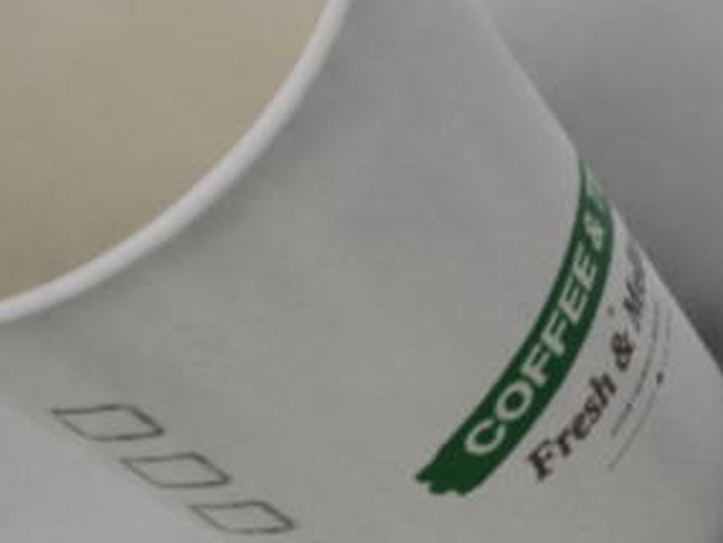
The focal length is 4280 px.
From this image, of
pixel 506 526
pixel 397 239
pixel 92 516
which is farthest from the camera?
pixel 92 516

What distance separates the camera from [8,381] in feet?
1.598

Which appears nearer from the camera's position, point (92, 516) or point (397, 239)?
point (397, 239)

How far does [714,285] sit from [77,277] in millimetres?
138

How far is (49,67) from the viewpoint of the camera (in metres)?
0.540

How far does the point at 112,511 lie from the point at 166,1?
103 millimetres

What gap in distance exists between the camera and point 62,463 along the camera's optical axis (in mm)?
628

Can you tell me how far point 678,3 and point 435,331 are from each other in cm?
13.3

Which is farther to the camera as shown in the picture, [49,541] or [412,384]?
[49,541]

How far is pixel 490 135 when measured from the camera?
49.4 centimetres

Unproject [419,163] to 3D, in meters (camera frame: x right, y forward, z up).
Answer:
(0.007, 0.481, 0.012)

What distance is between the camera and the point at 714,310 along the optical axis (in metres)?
0.574

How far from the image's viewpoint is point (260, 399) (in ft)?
1.598

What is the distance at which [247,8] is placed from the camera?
0.543 m

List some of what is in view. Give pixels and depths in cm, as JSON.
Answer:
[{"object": "white paper cup", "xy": [107, 183], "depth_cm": 54.9}]

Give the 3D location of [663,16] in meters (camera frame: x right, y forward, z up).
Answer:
(0.043, 0.611, 0.036)

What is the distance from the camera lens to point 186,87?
21.63 inches

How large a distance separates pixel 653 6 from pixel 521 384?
0.399 feet
